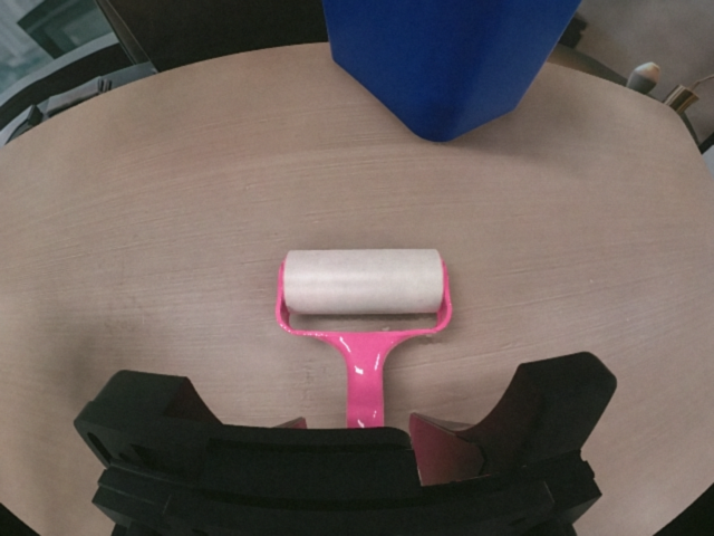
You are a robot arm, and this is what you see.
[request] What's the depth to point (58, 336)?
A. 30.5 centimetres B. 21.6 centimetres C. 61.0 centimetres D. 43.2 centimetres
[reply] B
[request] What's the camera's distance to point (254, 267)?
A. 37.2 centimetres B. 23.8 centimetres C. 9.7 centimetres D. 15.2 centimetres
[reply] B
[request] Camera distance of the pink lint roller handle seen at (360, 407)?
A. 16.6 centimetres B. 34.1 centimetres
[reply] A
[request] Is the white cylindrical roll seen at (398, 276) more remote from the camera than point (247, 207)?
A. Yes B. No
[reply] B
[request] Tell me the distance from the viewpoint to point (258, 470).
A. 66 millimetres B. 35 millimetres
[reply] B
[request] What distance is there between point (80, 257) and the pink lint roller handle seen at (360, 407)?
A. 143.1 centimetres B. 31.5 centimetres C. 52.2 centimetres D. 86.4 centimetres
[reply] B
